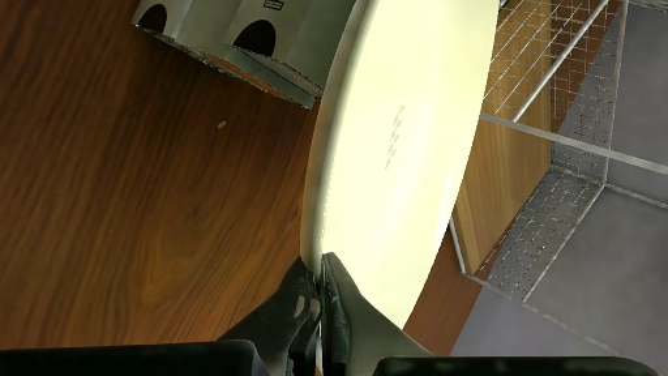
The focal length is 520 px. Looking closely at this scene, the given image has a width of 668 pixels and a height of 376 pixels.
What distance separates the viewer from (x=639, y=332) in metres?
0.608

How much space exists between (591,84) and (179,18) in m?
0.644

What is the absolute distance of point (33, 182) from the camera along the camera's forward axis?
0.225 metres

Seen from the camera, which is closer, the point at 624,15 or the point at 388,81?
the point at 388,81

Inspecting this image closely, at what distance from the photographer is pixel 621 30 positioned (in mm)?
476

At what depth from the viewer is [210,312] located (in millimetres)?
338

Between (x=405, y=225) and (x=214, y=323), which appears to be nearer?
(x=405, y=225)

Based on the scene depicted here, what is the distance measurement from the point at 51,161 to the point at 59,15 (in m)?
0.063

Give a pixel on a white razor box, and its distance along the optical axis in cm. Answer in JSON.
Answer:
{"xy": [205, 26], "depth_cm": 20.2}

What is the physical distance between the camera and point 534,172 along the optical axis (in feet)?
2.129

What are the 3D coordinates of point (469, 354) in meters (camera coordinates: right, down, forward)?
(0.186, 0.229, 0.710)

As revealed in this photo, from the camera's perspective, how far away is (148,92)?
0.249 meters

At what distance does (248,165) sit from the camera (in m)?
0.314

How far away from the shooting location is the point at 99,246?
261 mm

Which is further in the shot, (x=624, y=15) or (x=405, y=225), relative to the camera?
(x=624, y=15)

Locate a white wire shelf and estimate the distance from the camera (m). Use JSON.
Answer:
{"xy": [591, 148], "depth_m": 0.334}

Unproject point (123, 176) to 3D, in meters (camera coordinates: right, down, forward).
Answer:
(-0.105, -0.006, 0.256)

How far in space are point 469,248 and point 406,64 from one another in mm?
418

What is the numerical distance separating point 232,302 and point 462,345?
1.528 feet
